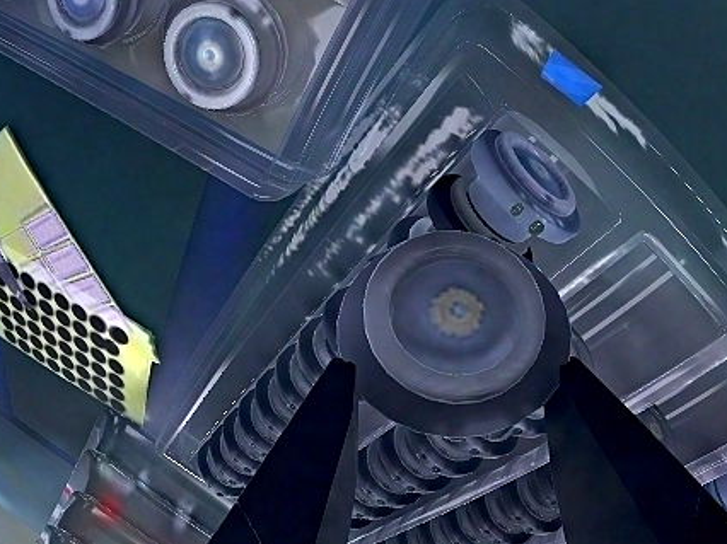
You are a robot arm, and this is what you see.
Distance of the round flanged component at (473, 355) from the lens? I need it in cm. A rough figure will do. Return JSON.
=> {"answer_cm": 9}
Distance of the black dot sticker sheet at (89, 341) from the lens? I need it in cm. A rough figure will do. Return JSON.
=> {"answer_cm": 30}
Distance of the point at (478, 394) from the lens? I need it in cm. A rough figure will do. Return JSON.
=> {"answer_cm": 8}
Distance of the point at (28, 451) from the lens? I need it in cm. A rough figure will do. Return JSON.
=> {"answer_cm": 46}
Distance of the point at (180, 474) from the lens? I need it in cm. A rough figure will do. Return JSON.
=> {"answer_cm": 35}
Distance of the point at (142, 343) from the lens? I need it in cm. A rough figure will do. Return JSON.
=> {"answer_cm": 29}
